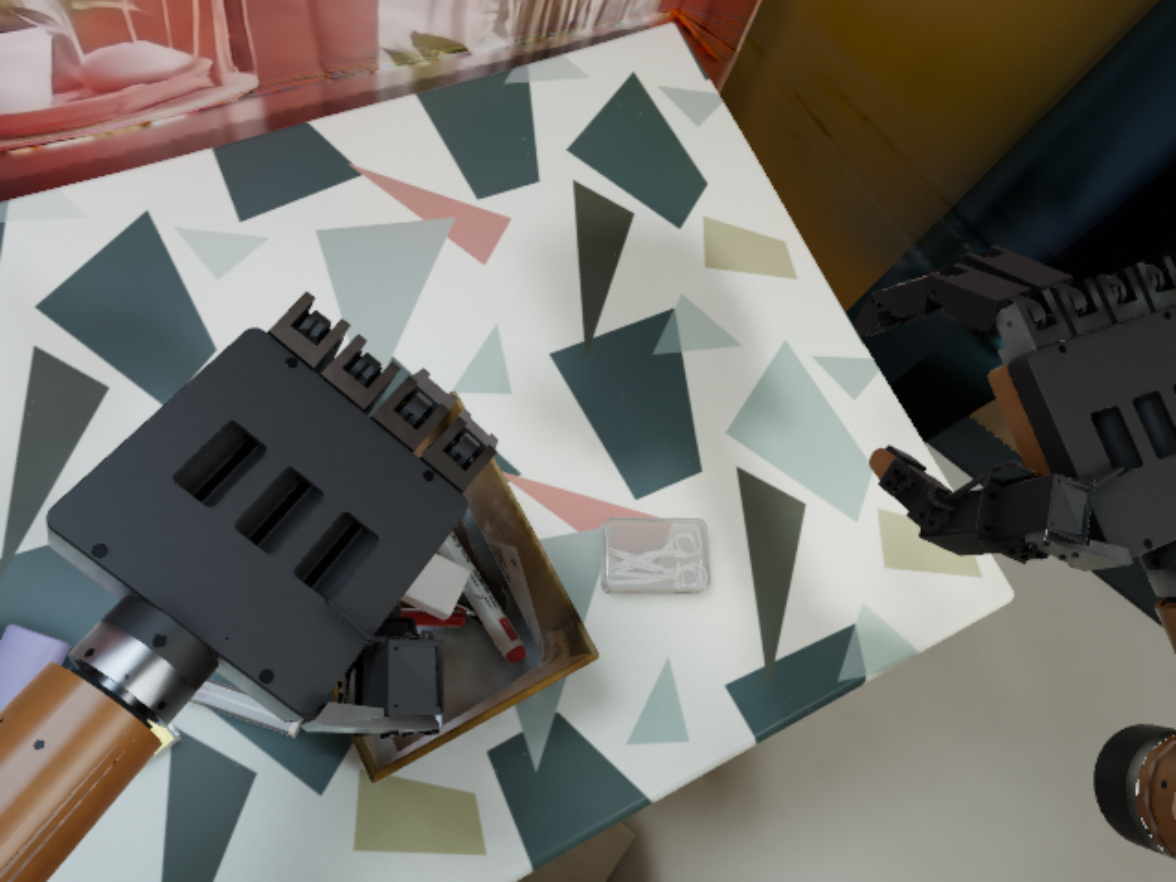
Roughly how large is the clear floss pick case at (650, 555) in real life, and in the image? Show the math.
Physical size ≈ 8.3 cm
Opposite edges: (601, 555), (708, 555)
Apparent size = 708 - 601 = 107 px
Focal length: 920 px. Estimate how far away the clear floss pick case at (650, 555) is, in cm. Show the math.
Depth = focal length × physical size / apparent size = 920 × 8.3 / 107 = 71.4 cm
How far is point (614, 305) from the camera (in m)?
0.783
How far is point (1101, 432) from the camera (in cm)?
50.0
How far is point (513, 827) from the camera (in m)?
0.630
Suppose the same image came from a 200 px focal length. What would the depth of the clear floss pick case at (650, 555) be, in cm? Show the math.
Depth = focal length × physical size / apparent size = 200 × 8.3 / 107 = 15.5 cm
